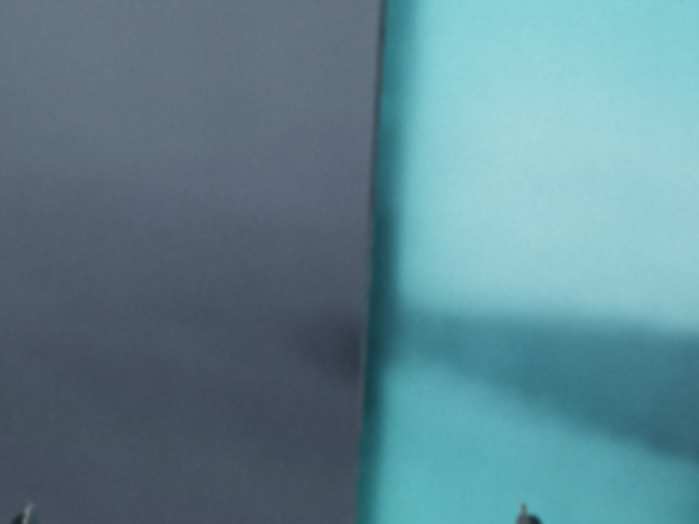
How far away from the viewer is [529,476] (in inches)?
6.92

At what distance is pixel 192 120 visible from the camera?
146 millimetres

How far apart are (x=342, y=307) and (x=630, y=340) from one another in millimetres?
35

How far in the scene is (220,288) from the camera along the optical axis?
0.532 ft

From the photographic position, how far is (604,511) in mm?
176

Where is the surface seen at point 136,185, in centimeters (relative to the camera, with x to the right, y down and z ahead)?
(-2.6, -0.9, 15.5)

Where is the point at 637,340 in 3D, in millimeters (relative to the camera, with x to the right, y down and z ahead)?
(35, 10, 156)

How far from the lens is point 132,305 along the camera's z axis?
0.553ft

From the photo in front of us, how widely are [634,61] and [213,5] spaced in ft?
0.15

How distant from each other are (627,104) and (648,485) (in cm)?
5.9

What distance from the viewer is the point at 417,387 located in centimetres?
17.1

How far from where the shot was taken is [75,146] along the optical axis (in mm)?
154

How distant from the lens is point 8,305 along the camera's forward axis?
17.5 centimetres

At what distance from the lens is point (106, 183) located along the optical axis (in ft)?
0.51

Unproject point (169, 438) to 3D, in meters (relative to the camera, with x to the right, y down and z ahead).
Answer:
(-0.027, 0.026, 0.184)
